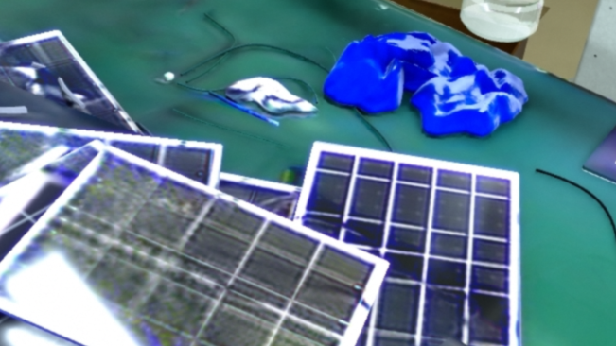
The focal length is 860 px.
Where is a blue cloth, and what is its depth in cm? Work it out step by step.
Location: (437, 88)
Edges: (341, 54), (518, 114)
Size in the image = √((518 − 341)² + (114 − 54)²) = 187 px
Actual size ≈ 18.2 cm
Depth = focal length × actual size / size in the image = 860 × 18.2 / 187 = 83.7 cm
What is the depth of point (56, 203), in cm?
60.2
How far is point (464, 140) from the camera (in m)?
0.814
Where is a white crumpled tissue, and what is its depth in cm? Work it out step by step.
Location: (244, 88)
Edges: (231, 83), (319, 111)
Size in the image = √((319 − 231)² + (111 − 83)²) = 92 px
Actual size ≈ 9.2 cm
Depth = focal length × actual size / size in the image = 860 × 9.2 / 92 = 86.0 cm
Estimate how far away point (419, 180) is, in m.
0.716
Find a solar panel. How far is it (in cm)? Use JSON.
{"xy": [305, 307], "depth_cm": 59.3}
